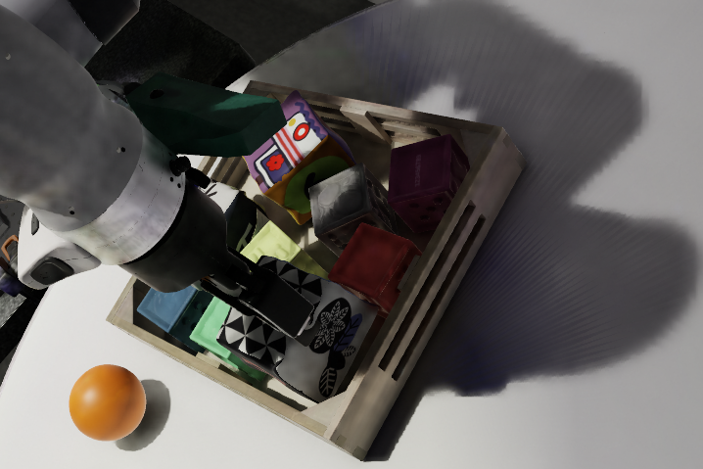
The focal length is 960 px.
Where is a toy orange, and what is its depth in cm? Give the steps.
Location: (96, 412)
Edges: (68, 402), (145, 402)
Apparent size = 145 - 68 = 77 px
True size ≈ 7.1 cm
Distance = focal length · true size / apparent size = 960 · 7.1 / 77 = 88.5 cm
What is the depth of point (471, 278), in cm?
77.5
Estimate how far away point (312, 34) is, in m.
1.033
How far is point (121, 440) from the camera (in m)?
0.921
